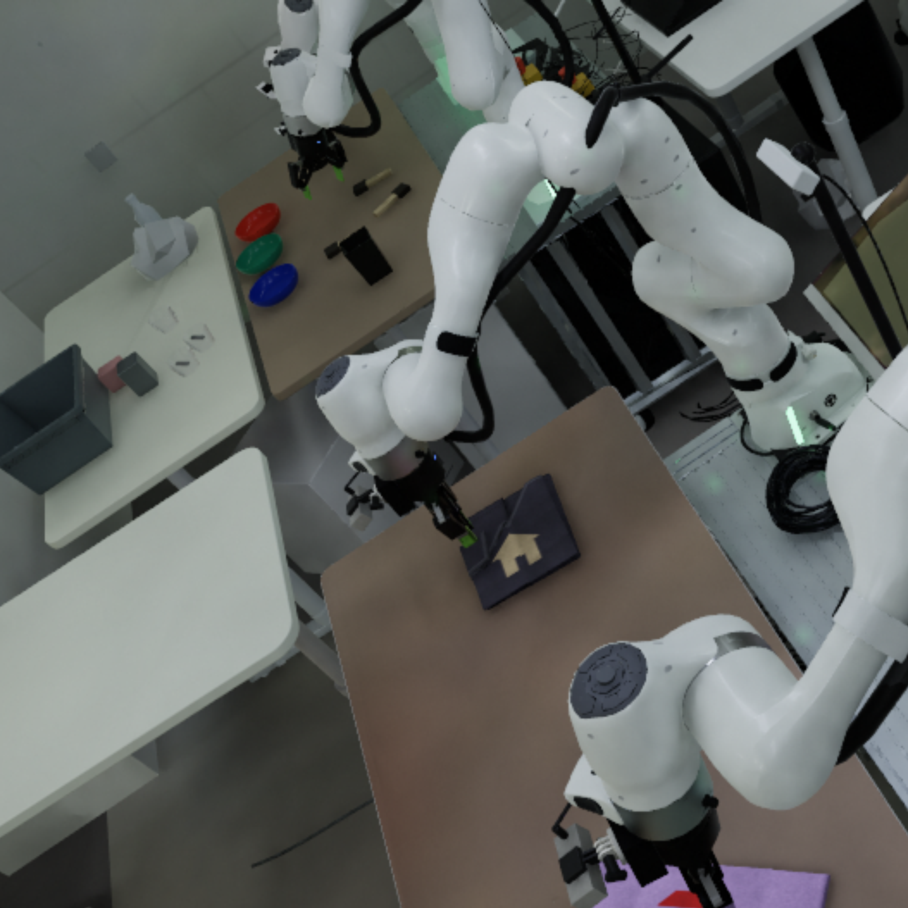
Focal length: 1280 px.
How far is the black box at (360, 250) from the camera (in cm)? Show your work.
Physical size ≈ 12.7 cm
Opposite edges: (350, 234), (380, 279)
Size in pixels = √((380 − 350)² + (279 − 234)²) = 54 px
Distance = focal length × physical size / size in pixels = 1280 × 12.7 / 54 = 301.0 cm
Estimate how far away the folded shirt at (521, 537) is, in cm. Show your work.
Physical size ≈ 17.6 cm
Opposite edges: (466, 569), (564, 513)
Size in pixels = √((564 − 466)² + (569 − 513)²) = 113 px
Distance = focal length × physical size / size in pixels = 1280 × 17.6 / 113 = 199.4 cm
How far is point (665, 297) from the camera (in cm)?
191.2
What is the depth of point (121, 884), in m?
3.224
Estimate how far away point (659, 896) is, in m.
1.505
